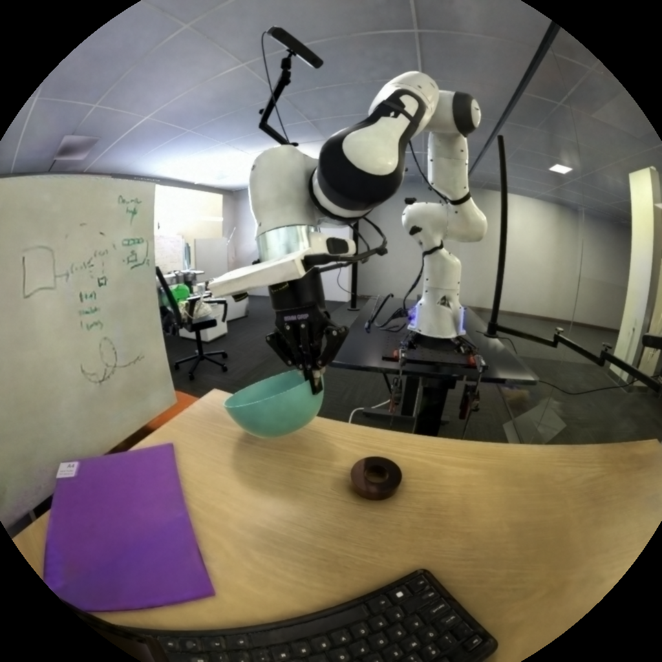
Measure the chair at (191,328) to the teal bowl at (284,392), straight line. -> About 197.9 centimeters.
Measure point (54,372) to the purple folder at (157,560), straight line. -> About 41.8 centimeters.
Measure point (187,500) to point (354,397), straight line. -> About 176.5 centimeters.
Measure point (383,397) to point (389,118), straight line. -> About 192.0 centimeters.
